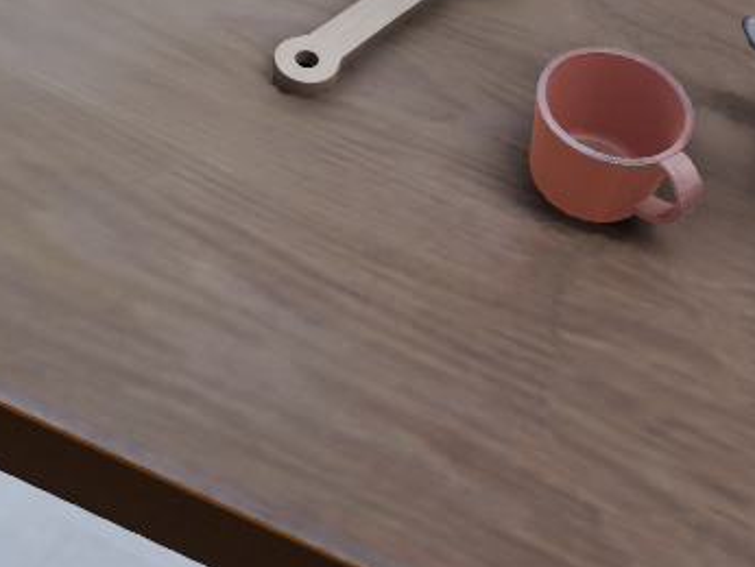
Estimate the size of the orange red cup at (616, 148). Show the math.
Actual size ≈ 6.5 cm
Edge pixels: (616, 48), (616, 219)
Size in the image = 219 - 48 = 171 px
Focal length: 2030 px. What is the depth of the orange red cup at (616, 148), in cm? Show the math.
Distance from the camera = focal length * actual size / size in the image = 2030 * 6.5 / 171 = 77.2 cm
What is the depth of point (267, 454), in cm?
65.7
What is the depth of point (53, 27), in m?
0.773
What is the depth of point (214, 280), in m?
0.703
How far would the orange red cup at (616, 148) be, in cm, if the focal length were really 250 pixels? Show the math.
Distance from the camera = focal length * actual size / size in the image = 250 * 6.5 / 171 = 9.5 cm
